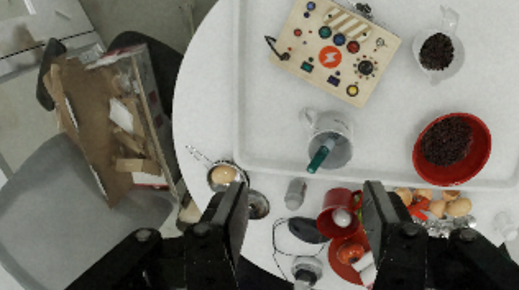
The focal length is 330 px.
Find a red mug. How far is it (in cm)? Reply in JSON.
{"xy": [344, 202], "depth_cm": 66.0}
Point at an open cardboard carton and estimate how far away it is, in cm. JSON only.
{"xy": [78, 89], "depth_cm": 78.3}
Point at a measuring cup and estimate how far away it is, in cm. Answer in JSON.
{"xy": [450, 72], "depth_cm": 52.0}
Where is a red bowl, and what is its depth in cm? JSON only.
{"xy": [452, 176], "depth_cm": 62.8}
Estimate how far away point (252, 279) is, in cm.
106.1
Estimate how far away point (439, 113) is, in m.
0.62
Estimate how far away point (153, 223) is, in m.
0.89
